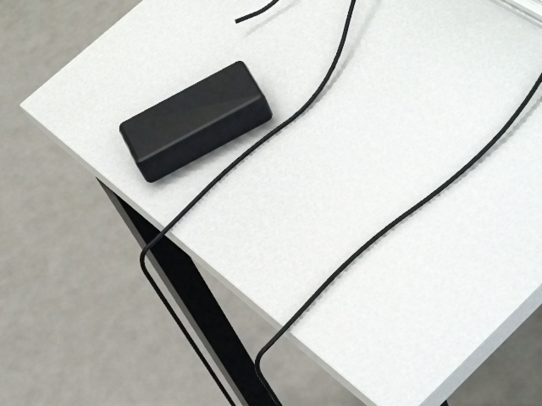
I'd like to know the width of the black rectangular box. Tell me briefly. Close to 0.06 m.
From this vantage point, how far off is the black rectangular box? Tell me briefly. 1.26 m, roughly.
How big is the black rectangular box along its longest side? Tell me briefly. close to 0.13 m
